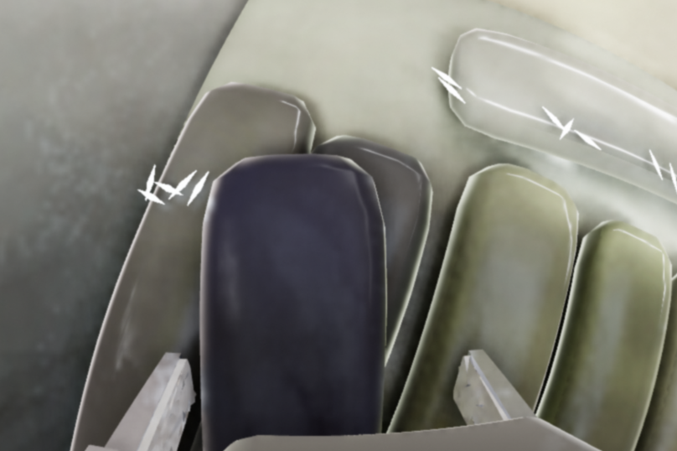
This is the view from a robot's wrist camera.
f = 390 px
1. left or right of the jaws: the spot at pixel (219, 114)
left
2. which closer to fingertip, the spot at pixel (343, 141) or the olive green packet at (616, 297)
the spot at pixel (343, 141)
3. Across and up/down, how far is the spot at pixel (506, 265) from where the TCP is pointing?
right: 2.4 inches, up: 0.9 inches
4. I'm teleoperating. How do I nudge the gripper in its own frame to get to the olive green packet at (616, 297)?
right: 4.3 inches, up: 0.5 inches, forward: 0.7 inches
